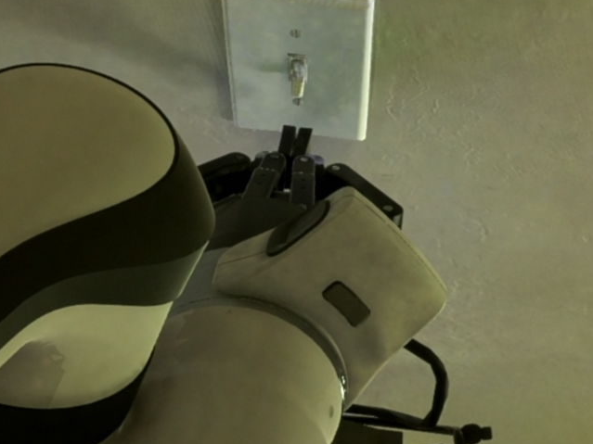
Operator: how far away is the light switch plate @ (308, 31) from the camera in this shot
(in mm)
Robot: 623mm
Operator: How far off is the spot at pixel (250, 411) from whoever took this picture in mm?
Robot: 410mm
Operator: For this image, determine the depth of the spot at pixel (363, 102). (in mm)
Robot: 669mm
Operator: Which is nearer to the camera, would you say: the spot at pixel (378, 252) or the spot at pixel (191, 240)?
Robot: the spot at pixel (191, 240)
